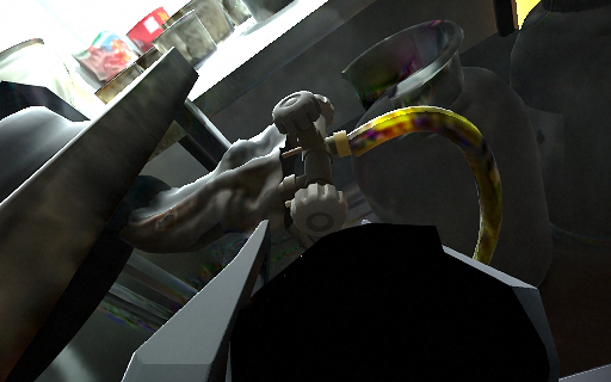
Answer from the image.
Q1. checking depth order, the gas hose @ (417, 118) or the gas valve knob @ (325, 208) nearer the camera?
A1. The gas valve knob

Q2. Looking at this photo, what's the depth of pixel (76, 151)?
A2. Roughly 183 mm

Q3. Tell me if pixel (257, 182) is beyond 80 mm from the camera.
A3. Yep

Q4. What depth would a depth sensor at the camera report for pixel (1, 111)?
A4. Roughly 254 mm

